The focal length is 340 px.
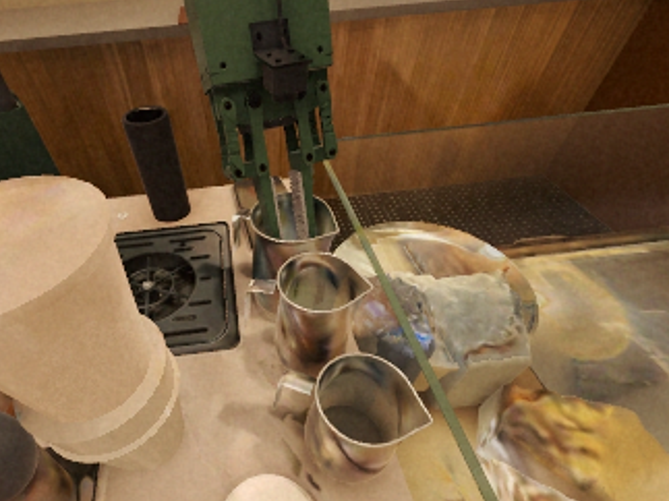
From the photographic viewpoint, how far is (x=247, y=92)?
0.846 ft

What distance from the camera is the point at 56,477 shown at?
0.548 feet

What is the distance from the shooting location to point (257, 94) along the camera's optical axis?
257 mm

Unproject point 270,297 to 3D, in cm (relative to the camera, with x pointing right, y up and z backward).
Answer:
(-6.9, -4.8, -31.6)

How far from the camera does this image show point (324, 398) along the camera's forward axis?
0.263 meters

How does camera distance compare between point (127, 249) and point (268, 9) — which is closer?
point (268, 9)

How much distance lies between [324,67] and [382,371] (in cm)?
22.3

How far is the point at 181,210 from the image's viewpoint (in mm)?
424

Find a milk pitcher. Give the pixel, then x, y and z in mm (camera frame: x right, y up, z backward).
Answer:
(346, 394), at (2, -118, -270)

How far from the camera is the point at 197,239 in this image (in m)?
0.413

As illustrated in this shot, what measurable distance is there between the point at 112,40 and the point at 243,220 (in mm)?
1264

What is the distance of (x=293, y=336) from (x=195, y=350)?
4.28 inches

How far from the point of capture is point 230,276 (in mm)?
368

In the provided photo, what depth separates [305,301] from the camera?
0.312 meters

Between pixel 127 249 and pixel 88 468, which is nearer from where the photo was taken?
pixel 88 468

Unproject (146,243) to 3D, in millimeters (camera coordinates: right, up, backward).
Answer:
(-246, 7, -392)

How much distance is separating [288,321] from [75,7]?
6.685 ft
